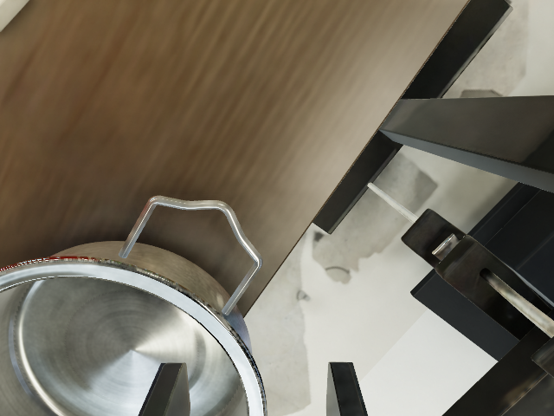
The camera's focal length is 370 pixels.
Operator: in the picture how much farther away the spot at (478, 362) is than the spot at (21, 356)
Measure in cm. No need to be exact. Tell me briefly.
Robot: 87 cm behind.
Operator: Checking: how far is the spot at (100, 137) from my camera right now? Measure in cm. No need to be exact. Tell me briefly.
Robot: Approximately 11 cm.
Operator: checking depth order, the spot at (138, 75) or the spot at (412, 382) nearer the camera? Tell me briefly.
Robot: The spot at (138, 75) is the nearer one.
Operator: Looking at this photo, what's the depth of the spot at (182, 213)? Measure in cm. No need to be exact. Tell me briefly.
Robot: Roughly 12 cm.
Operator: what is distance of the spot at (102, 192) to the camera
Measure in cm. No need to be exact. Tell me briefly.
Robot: 12 cm or so.
